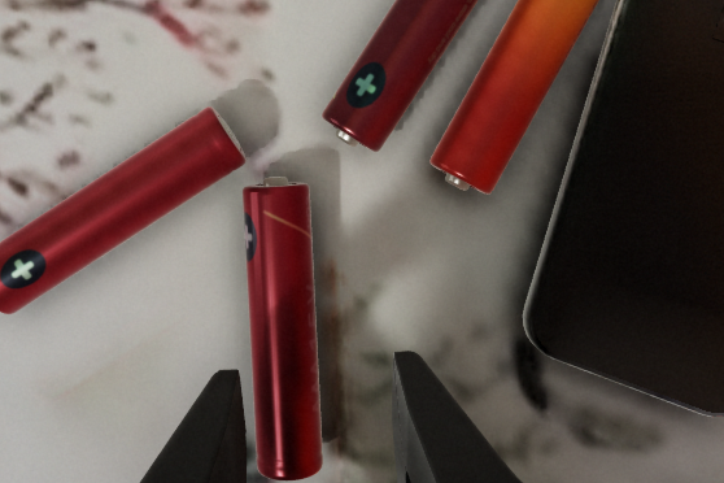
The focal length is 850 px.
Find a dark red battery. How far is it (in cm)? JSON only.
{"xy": [389, 88], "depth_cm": 12.1}
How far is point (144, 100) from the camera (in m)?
0.13
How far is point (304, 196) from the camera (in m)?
0.12
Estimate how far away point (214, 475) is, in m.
0.09
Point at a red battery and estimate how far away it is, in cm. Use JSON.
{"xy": [271, 379], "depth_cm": 12.4}
